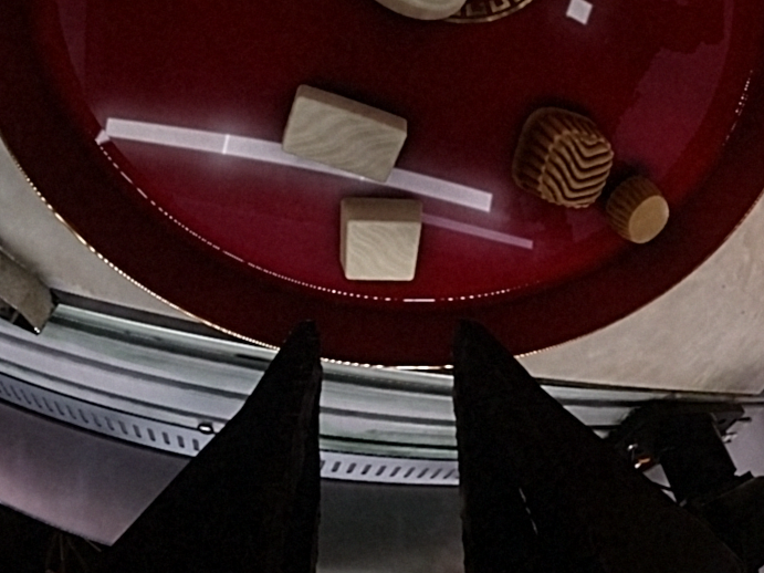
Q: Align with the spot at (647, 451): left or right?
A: right
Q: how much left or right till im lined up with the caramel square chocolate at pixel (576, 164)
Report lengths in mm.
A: 60 millimeters right
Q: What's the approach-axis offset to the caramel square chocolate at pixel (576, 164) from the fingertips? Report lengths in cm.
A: 4.1 centimeters
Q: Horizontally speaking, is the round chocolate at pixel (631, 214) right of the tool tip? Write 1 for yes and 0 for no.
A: 1
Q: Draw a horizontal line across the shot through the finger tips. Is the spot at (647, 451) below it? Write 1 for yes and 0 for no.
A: 1
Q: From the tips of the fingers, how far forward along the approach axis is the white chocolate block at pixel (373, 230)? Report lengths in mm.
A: 44 millimeters
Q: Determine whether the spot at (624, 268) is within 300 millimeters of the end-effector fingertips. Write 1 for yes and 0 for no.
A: 1
